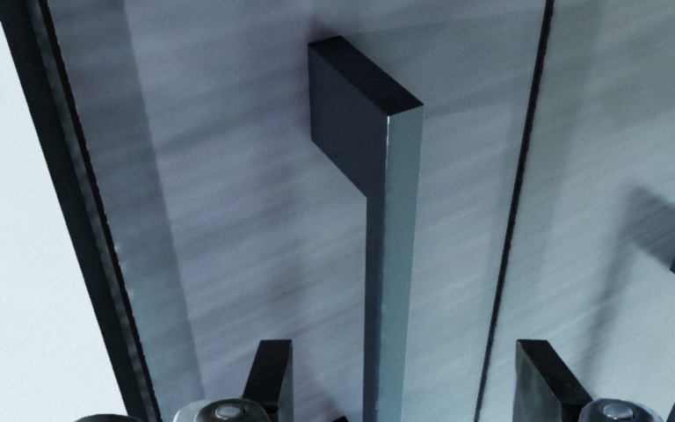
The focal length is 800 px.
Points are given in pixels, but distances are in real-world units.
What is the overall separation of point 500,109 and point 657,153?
0.12m

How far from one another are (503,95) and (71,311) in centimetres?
15.9

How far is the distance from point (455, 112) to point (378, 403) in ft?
0.34

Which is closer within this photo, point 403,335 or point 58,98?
point 58,98

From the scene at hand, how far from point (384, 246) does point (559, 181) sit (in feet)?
0.45

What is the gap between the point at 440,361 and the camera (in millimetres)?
364

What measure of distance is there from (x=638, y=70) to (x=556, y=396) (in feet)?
0.69

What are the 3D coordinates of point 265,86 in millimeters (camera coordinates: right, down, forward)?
(-20, -34, 220)

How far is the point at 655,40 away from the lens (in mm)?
309

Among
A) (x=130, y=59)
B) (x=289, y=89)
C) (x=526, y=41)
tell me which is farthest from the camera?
(x=526, y=41)

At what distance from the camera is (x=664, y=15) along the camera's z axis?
30.3 centimetres

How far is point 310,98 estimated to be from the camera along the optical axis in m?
0.23

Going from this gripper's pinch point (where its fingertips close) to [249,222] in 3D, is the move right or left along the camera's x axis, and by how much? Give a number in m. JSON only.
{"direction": "left", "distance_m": 0.041}

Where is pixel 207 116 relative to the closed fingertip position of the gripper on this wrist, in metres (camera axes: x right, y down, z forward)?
(-0.049, -0.063, 0.034)

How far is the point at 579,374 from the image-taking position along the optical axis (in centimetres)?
46.3

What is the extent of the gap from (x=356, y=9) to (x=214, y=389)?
145mm

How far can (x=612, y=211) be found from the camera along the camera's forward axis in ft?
1.21

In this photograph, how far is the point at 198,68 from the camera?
205mm

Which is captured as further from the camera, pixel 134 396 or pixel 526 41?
pixel 134 396

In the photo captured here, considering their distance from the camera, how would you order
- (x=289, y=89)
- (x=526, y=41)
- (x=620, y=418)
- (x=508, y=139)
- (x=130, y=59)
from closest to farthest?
1. (x=620, y=418)
2. (x=130, y=59)
3. (x=289, y=89)
4. (x=526, y=41)
5. (x=508, y=139)

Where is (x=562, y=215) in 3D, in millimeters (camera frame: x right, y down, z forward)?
(99, 2, 348)

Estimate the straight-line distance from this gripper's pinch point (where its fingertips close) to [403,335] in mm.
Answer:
74

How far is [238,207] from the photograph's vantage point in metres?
0.24

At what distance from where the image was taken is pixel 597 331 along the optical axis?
44.1 cm

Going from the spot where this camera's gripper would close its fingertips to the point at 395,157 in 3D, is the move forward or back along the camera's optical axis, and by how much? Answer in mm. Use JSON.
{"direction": "forward", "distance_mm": 22}

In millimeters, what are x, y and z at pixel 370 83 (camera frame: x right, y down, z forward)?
(8, -33, 204)
